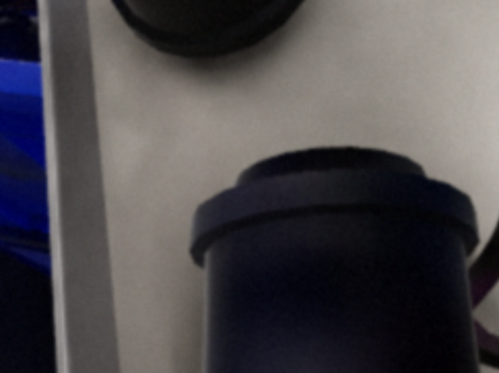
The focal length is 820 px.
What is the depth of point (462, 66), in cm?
16.4
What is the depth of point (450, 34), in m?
0.168
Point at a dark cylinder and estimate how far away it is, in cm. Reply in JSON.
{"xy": [322, 355], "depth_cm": 10.5}
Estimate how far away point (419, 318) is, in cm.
10.9
